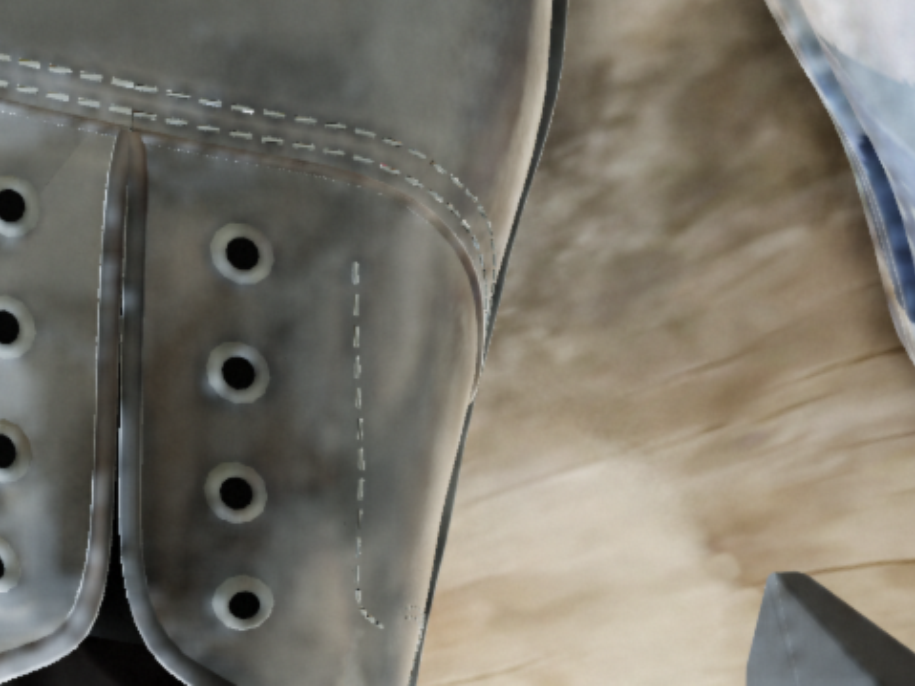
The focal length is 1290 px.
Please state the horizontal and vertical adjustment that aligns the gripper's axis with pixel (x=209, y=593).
1 centimeter to the left, then 2 centimeters down
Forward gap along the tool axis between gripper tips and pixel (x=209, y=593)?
2 centimeters
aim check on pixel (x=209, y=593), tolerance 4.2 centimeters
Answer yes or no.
yes
